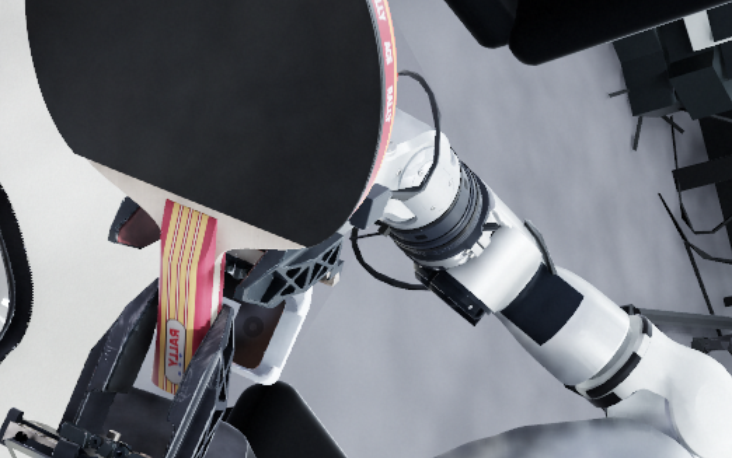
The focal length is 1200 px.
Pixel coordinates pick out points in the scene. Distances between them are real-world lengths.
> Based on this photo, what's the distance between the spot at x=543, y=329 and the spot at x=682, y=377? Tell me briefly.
Best guess: 9.9 cm.
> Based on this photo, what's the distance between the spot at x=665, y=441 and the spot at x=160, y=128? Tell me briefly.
Best guess: 45.7 cm.
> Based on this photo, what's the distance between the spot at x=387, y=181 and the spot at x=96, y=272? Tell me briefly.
Best guess: 23.5 cm.
